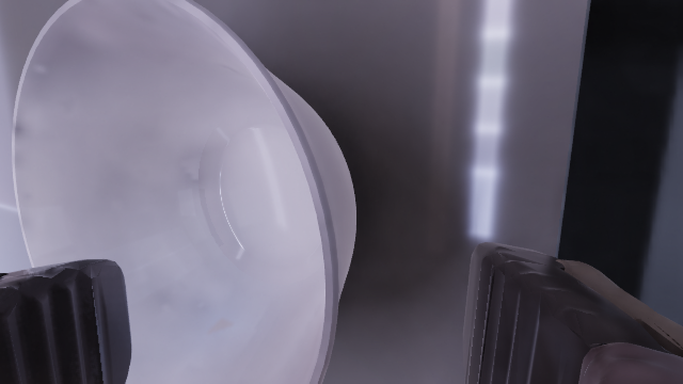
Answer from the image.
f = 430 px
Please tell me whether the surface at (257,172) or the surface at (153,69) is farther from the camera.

The surface at (257,172)

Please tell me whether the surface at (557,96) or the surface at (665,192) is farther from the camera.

The surface at (665,192)

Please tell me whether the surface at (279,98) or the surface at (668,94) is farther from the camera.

The surface at (668,94)

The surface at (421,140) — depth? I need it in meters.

Approximately 0.139 metres

